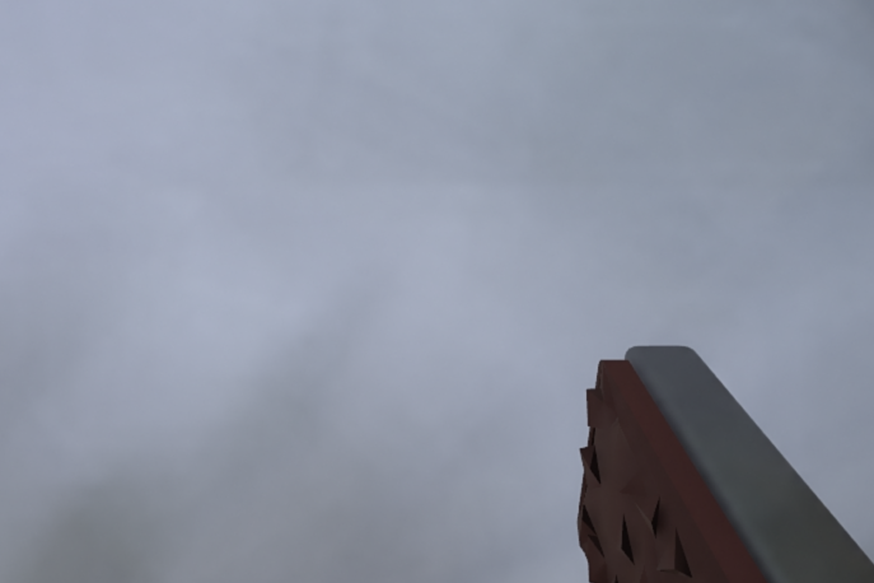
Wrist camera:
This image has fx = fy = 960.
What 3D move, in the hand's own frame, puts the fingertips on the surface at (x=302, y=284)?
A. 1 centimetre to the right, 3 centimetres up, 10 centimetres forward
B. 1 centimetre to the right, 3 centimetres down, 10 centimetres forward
B. 1 centimetre to the right, 3 centimetres down, 10 centimetres forward

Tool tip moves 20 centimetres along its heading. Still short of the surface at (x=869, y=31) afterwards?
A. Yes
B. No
B. No

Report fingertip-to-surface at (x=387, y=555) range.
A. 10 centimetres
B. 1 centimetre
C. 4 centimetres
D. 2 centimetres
A. 10 centimetres

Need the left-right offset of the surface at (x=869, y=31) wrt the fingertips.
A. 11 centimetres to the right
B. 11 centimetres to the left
A. 11 centimetres to the right

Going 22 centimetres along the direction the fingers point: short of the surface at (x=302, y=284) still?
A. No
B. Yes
A. No

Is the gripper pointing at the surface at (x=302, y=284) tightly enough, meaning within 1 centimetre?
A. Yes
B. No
B. No

